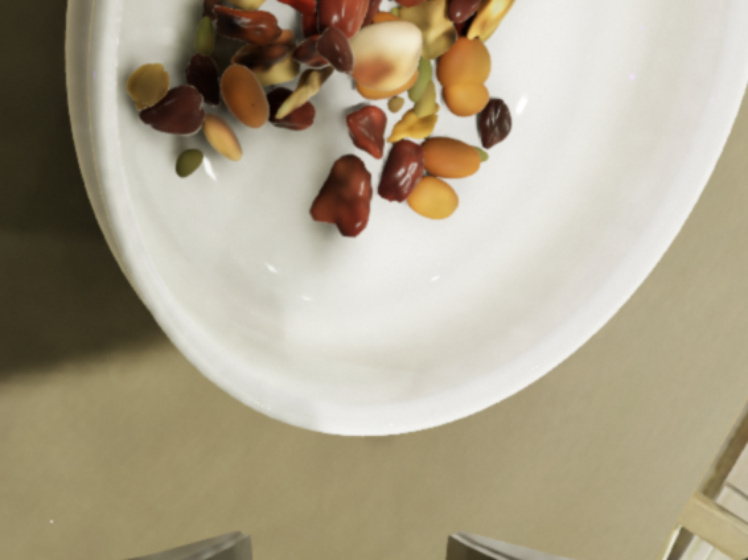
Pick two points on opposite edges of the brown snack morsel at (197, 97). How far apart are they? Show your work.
Real size ~ 1.9 cm
Edges: (183, 135), (213, 59)
Size in the image = sqrt((213 - 183)**2 + (135 - 59)**2) = 82 px
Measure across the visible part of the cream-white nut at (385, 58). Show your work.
Real size ~ 1.7 cm
Edges: (385, 21), (385, 91)
Size in the image = 91 - 21 = 70 px
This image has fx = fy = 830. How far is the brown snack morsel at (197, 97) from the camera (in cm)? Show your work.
Depth = focal length * real size / size in the image = 830 * 1.9 / 82 = 19.2 cm
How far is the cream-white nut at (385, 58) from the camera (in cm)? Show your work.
Depth = focal length * real size / size in the image = 830 * 1.7 / 70 = 20.2 cm
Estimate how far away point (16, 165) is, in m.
0.196
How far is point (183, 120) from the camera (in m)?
0.183
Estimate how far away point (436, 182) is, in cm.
23.3
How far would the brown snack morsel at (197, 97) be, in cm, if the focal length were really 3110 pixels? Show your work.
Depth = focal length * real size / size in the image = 3110 * 1.9 / 82 = 72.1 cm
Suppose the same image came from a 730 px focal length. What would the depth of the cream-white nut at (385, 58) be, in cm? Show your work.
Depth = focal length * real size / size in the image = 730 * 1.7 / 70 = 17.7 cm
